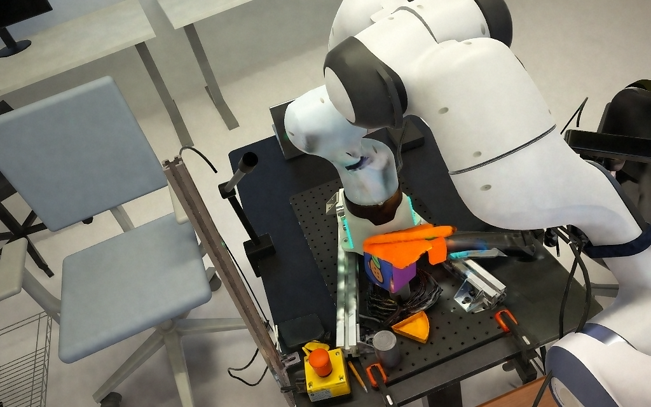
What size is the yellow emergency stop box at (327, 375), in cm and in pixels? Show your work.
Real size: about 10.1 cm
Endpoints: (295, 381), (347, 372)
Size in pixels = sqrt((347 - 295)^2 + (381 - 372)^2) = 53 px
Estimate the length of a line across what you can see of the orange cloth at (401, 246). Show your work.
Real size: about 16.4 cm
Endpoints: (366, 251), (445, 242)
Size in pixels = sqrt((445 - 366)^2 + (251 - 242)^2) = 80 px
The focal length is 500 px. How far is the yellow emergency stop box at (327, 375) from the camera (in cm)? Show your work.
Depth = focal length * real size / size in pixels = 500 * 10.1 / 53 = 95.3 cm
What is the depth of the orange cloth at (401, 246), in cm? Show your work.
Depth = focal length * real size / size in pixels = 500 * 16.4 / 80 = 102.5 cm
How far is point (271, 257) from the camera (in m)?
1.229
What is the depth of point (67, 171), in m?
1.625
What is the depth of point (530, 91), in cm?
45.3
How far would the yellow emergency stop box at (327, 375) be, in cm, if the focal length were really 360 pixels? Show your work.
Depth = focal length * real size / size in pixels = 360 * 10.1 / 53 = 68.6 cm
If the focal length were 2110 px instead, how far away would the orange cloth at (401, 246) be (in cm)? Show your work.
Depth = focal length * real size / size in pixels = 2110 * 16.4 / 80 = 432.6 cm
